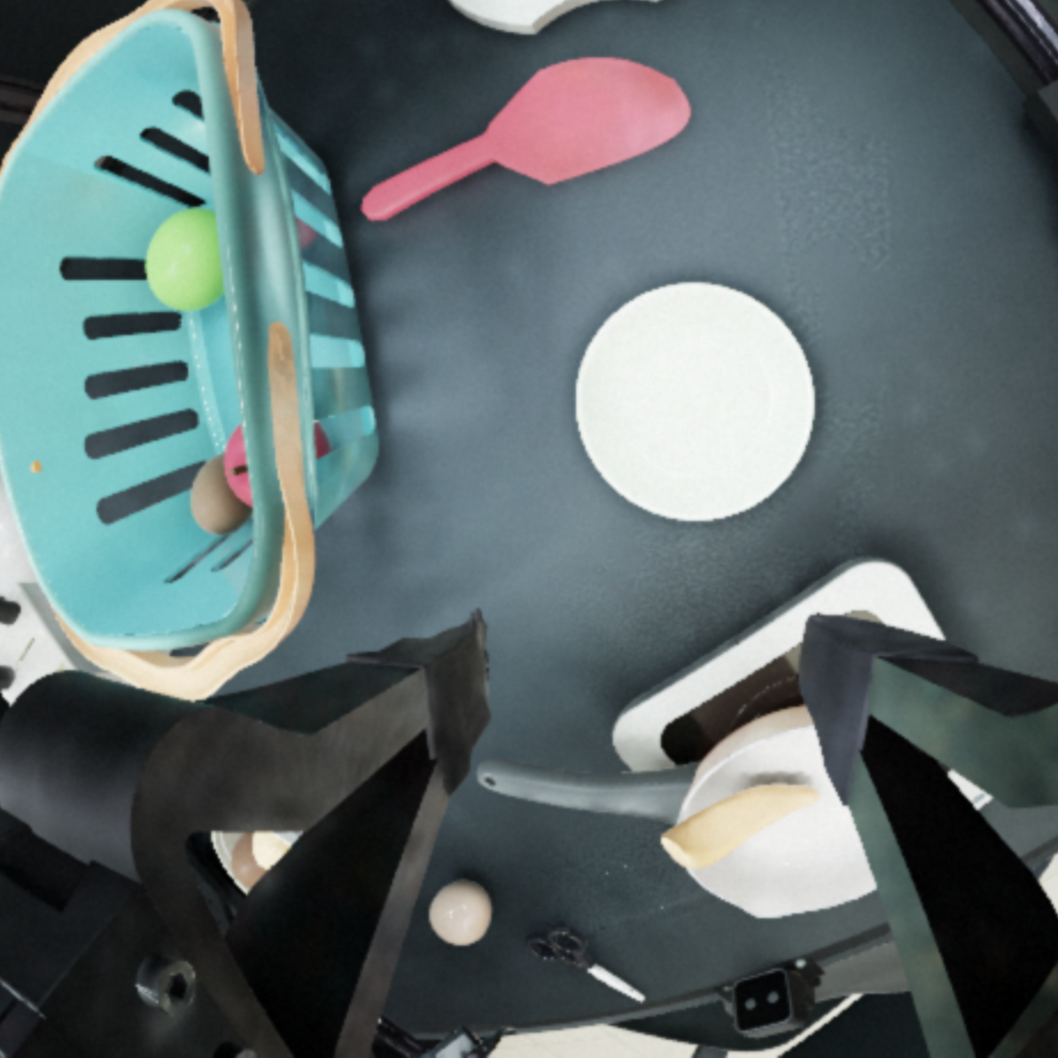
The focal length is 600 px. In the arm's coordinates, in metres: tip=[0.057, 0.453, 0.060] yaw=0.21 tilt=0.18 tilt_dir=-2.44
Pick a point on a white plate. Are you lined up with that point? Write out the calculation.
White plate: at (737, 402)
Spot straight below the gripper: (680, 482)
Error right in the picture ≈ 0.023 m
Error up in the picture ≈ 0.035 m
Picture right, in the arm's axes = (cos(yaw), sin(yaw)) = (cos(0.21), sin(0.21)) = (0.978, 0.208)
Picture up, in the arm's axes = (-sin(yaw), cos(yaw)) = (-0.208, 0.978)
Move = error right * picture right + error up * picture up = 0.023 * (0.978, 0.208) + 0.035 * (-0.208, 0.978) = (0.015, 0.039) m
Goal = tip + move = (0.057, 0.453) + (0.015, 0.039) = (0.072, 0.492) m
Distance to move = sqrt(0.015^2 + 0.039^2) = 0.042 m
Lined up (within 0.02 m)? 0.042 >= 0.02, so no
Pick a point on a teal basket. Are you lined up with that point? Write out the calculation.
Teal basket: at (258, 382)
Spot straight below the gripper: (680, 482)
Error right in the picture ≈ -0.112 m
Error up in the picture ≈ 0.050 m
Picture right, in the arm's axes = (cos(yaw), sin(yaw)) = (cos(0.21), sin(0.21)) = (0.978, 0.208)
Picture up, in the arm's axes = (-sin(yaw), cos(yaw)) = (-0.208, 0.978)
Move = error right * picture right + error up * picture up = -0.112 * (0.978, 0.208) + 0.050 * (-0.208, 0.978) = (-0.120, 0.026) m
Goal = tip + move = (0.057, 0.453) + (-0.120, 0.026) = (-0.063, 0.479) m
Distance to move = sqrt((-0.120)^2 + 0.026^2) = 0.123 m
Lined up (within 0.02 m)? 0.123 >= 0.02, so no
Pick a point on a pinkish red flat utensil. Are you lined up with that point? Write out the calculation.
Pinkish red flat utensil: at (600, 125)
Spot straight below the gripper: (680, 482)
Error right in the picture ≈ -0.036 m
Error up in the picture ≈ 0.159 m
Picture right, in the arm's axes = (cos(yaw), sin(yaw)) = (cos(0.21), sin(0.21)) = (0.978, 0.208)
Picture up, in the arm's axes = (-sin(yaw), cos(yaw)) = (-0.208, 0.978)
Move = error right * picture right + error up * picture up = -0.036 * (0.978, 0.208) + 0.159 * (-0.208, 0.978) = (-0.068, 0.148) m
Goal = tip + move = (0.057, 0.453) + (-0.068, 0.148) = (-0.011, 0.601) m
Distance to move = sqrt((-0.068)^2 + 0.148^2) = 0.163 m
Lined up (within 0.02 m)? 0.163 >= 0.02, so no
